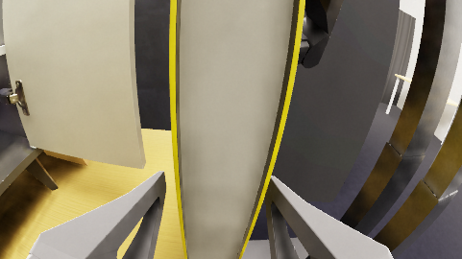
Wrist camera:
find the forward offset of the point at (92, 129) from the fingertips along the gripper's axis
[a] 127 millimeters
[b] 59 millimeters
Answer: a
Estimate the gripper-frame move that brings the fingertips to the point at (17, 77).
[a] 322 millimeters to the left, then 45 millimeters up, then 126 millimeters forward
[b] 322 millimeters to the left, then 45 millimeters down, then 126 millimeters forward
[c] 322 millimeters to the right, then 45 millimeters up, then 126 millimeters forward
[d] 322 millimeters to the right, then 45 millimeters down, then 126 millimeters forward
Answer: a
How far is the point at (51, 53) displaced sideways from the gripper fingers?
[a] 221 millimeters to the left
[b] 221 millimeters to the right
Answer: a
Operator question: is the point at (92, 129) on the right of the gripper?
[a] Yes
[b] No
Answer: b
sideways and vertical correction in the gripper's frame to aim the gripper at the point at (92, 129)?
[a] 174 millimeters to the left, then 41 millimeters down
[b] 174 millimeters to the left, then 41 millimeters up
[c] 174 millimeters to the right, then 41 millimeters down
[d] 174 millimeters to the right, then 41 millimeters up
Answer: a
